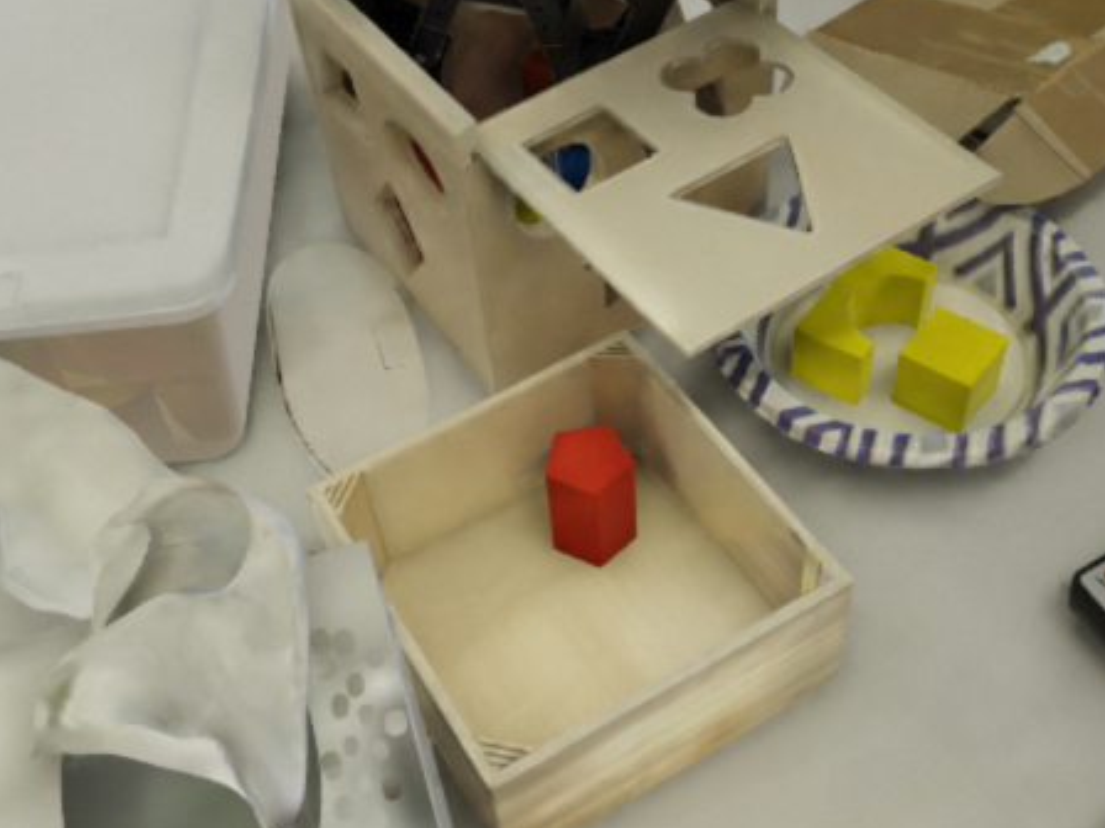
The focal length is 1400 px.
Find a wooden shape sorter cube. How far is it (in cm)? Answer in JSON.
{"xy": [716, 126], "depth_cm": 47.8}
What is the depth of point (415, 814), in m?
0.33
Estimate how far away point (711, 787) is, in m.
0.46
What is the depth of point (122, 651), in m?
0.33
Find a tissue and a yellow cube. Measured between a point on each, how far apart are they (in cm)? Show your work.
Tissue: at (223, 568), depth: about 34.6 cm
Yellow cube: at (943, 393), depth: about 52.9 cm
Gap across the image: about 24.5 cm
Depth gap = 52.9 - 34.6 = 18.3 cm
Total distance = sqrt(gap across the image^2 + depth gap^2) = sqrt(24.5^2 + 18.3^2) = 30.6 cm
